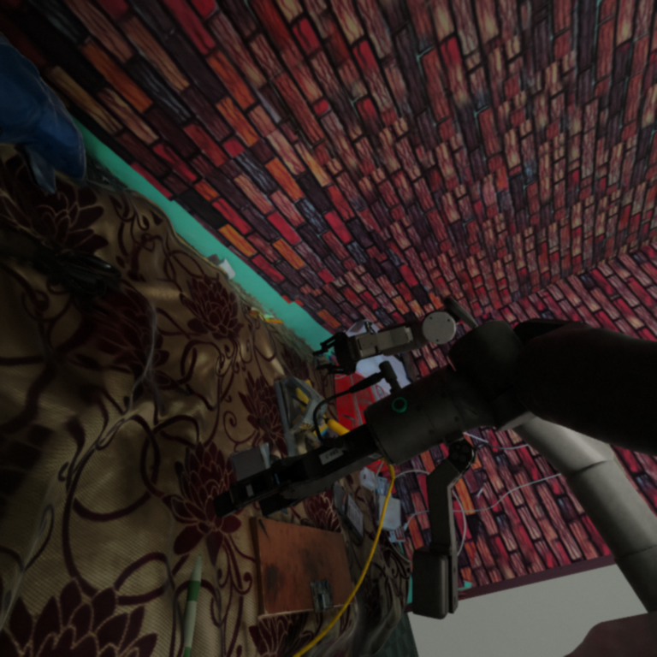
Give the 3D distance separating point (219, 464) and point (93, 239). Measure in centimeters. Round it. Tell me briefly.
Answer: Straight-line distance, point (219, 464) to point (93, 239): 33 centimetres.
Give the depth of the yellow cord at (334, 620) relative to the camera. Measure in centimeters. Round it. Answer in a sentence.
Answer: The yellow cord at (334, 620) lies at roughly 54 centimetres from the camera.
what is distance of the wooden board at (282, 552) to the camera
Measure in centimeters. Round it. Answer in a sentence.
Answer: The camera sees the wooden board at (282, 552) at a depth of 59 centimetres.
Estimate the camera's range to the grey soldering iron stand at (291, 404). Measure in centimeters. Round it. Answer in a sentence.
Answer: The camera sees the grey soldering iron stand at (291, 404) at a depth of 83 centimetres.
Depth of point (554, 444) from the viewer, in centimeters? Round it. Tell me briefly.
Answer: Point (554, 444) sits 69 centimetres from the camera.
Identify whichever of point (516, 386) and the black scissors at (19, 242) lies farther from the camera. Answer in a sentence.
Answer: Checking point (516, 386) against the black scissors at (19, 242), the farther from the camera turns out to be the black scissors at (19, 242).
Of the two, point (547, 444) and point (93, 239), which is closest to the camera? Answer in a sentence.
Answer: Measured from the camera, the closer of point (547, 444) and point (93, 239) is point (93, 239).
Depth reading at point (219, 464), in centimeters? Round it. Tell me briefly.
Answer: The distance between the lens and point (219, 464) is 56 centimetres.
